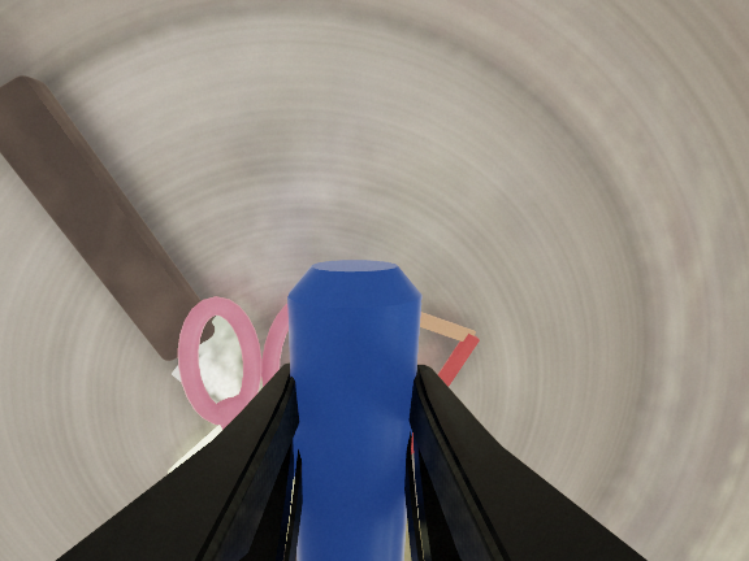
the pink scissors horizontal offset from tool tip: Left 5.9 centimeters
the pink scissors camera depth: 17.1 centimeters
